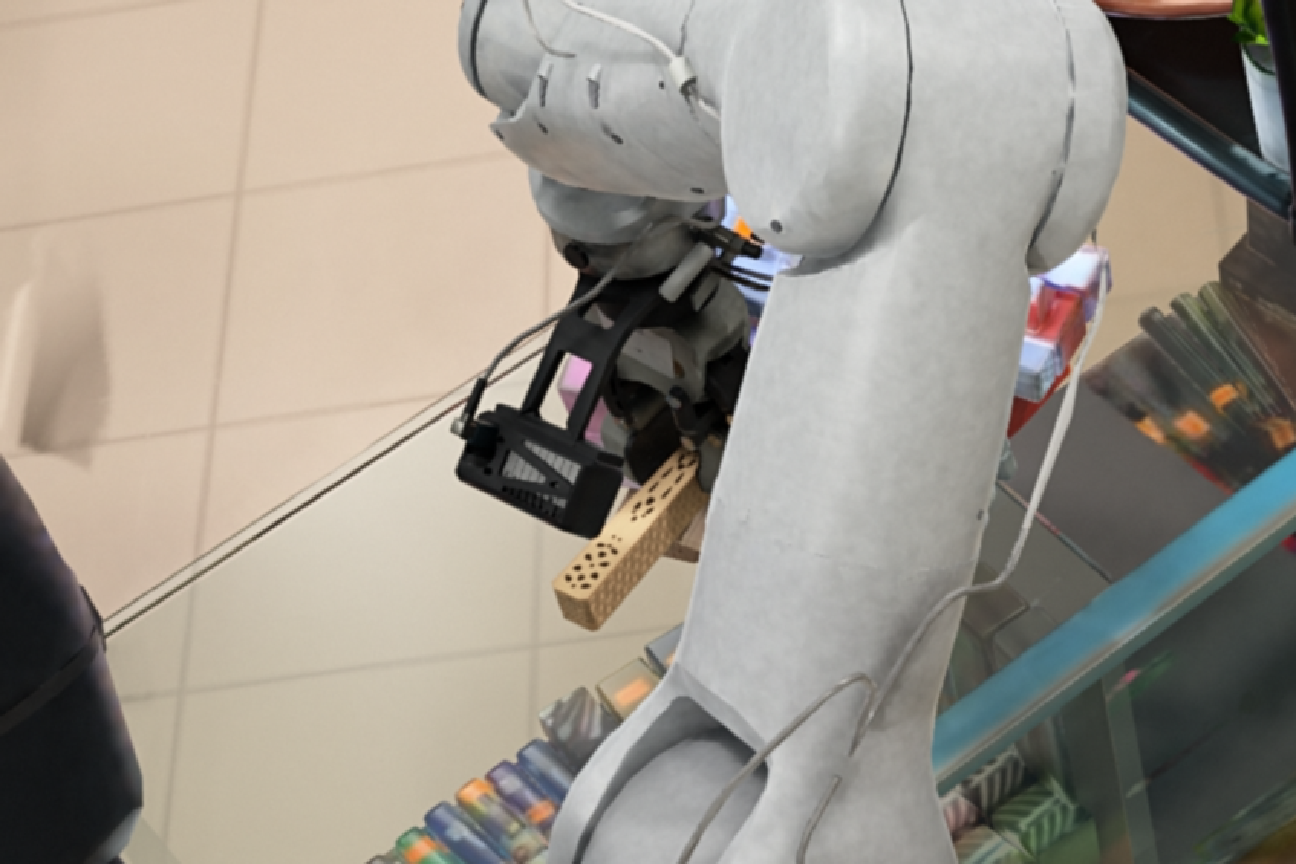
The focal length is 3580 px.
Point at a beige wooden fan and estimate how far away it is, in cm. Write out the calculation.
Location: (577, 584)
Opposite edges: (613, 518), (659, 557)
Size in the image = √((659 − 613)² + (557 − 518)²) = 60 px
True size ≈ 2.8 cm
Depth = focal length × true size ÷ size in the image = 3580 × 2.8 ÷ 60 = 167.1 cm
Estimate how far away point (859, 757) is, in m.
1.21
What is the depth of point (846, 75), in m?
1.12
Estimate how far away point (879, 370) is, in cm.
115.6
